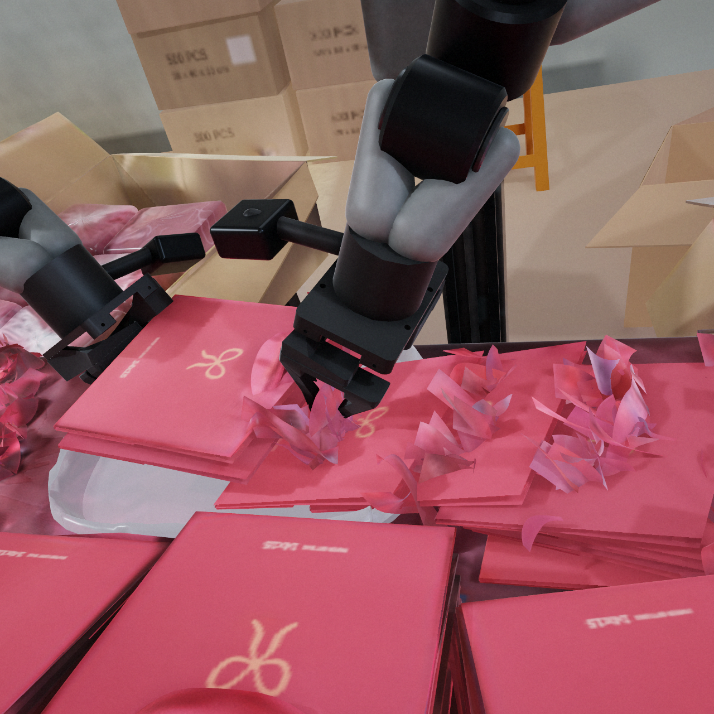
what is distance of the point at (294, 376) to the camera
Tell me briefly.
Looks like 38.7 centimeters.
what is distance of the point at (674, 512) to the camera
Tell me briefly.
Looks like 30.4 centimeters.
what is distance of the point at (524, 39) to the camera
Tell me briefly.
Looks like 30.0 centimeters.
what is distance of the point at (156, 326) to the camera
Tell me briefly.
Looks like 46.0 centimeters.
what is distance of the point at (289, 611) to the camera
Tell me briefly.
Looks like 26.8 centimeters.
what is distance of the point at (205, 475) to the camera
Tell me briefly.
Looks like 38.7 centimeters.
